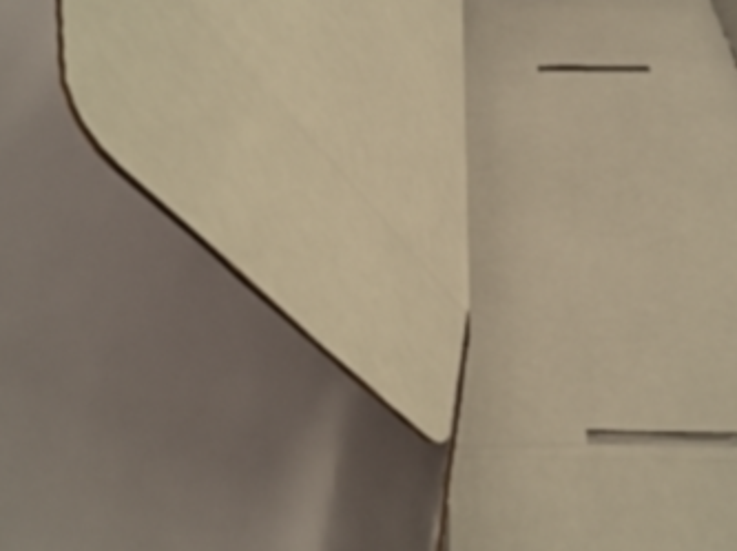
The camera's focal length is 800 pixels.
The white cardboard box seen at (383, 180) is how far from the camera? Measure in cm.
13.8 cm.
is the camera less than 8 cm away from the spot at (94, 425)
no
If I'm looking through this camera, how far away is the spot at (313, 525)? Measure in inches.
Around 6.6 in.
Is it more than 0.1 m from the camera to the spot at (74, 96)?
no
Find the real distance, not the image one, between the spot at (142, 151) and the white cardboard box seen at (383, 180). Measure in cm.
Around 6.3 cm.
